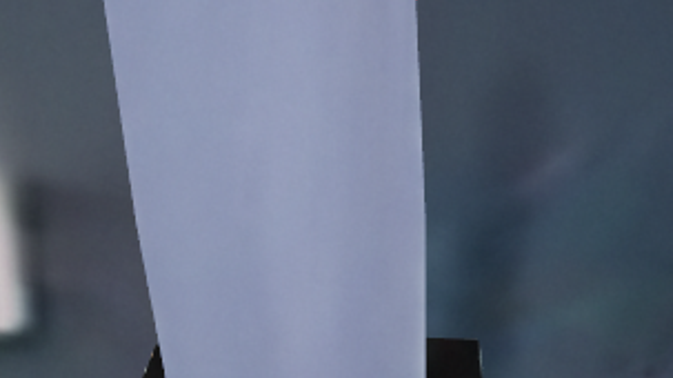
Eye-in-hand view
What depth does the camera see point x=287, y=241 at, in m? about 0.093 meters
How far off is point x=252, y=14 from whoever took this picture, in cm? about 8.4 centimeters
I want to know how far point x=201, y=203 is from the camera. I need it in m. about 0.093 meters
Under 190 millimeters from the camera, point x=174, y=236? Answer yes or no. yes
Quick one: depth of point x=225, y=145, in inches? about 3.5 inches
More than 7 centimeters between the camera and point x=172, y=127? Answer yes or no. yes
